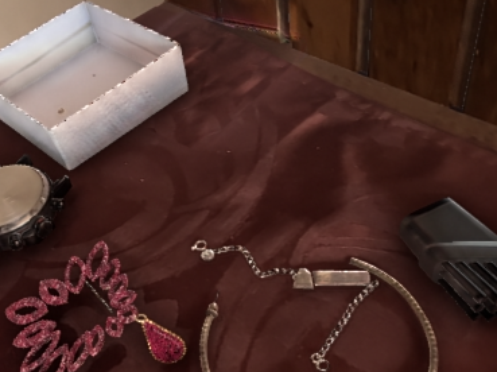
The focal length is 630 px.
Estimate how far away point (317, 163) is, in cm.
30.1
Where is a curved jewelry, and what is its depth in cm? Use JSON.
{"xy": [419, 313], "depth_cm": 23.6}
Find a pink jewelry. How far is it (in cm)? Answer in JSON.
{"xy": [164, 348], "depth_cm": 23.9}
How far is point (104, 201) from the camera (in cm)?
30.9
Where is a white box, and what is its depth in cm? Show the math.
Position in the image: (113, 59)
Edge pixels: (9, 126), (151, 31)
Apparent size = √((151 - 9)² + (126 - 31)²) = 171 px
True size ≈ 9.5 cm
Depth = focal length · true size / apparent size = 630 · 9.5 / 171 = 35.0 cm
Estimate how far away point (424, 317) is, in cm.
23.5
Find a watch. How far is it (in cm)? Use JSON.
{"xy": [32, 197], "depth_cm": 29.7}
